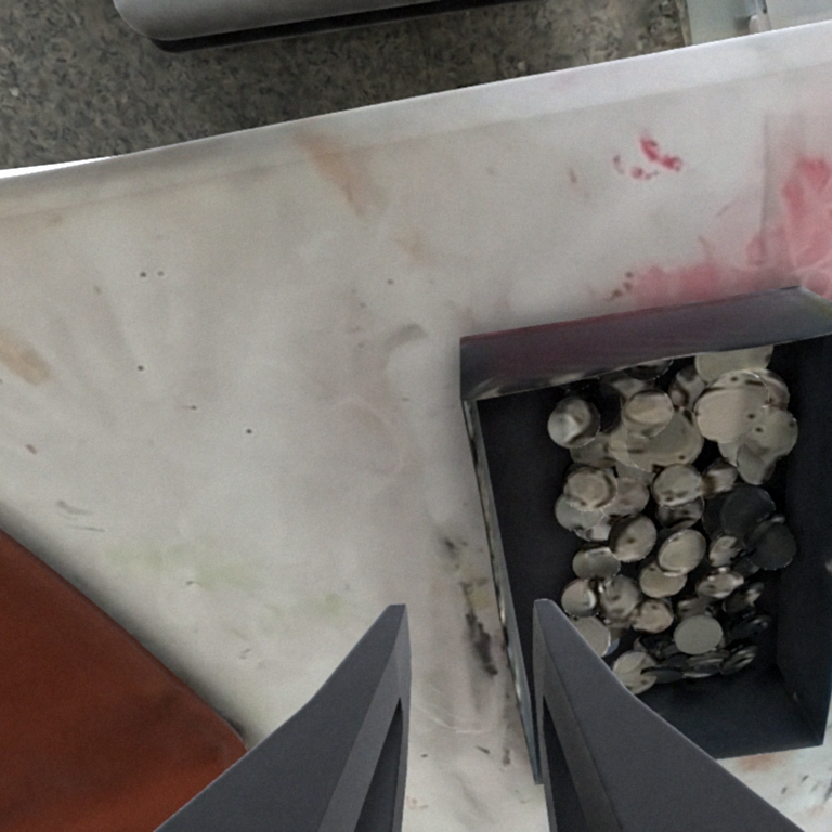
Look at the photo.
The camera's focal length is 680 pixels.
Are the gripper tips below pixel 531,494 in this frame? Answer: Yes.
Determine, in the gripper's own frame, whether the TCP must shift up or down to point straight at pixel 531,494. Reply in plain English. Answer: It's down in the gripper's frame.
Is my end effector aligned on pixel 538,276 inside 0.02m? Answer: no
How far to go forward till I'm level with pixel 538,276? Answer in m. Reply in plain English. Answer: Around 0.068m to go.
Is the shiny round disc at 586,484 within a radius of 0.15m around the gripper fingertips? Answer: yes
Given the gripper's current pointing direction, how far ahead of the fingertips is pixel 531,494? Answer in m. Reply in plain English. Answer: 0.066m ahead.
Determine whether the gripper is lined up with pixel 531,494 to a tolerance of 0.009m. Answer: no
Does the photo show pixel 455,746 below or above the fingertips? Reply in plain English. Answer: Pixel 455,746 appears below the fingertips in the photo.
